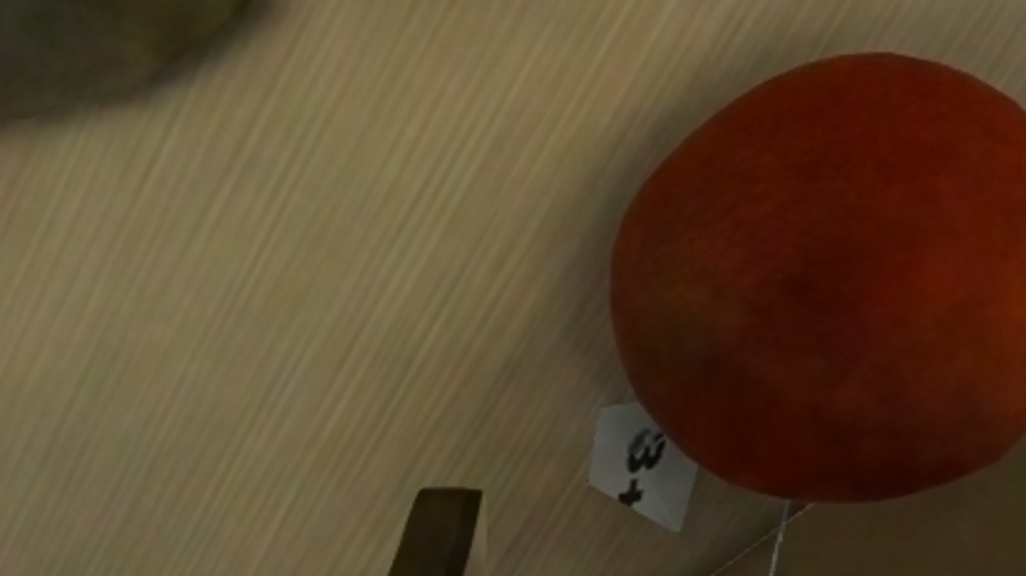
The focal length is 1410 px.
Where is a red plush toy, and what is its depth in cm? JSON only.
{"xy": [878, 301], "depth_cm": 20.5}
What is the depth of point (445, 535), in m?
0.141
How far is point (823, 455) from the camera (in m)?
0.220
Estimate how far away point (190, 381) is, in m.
0.254
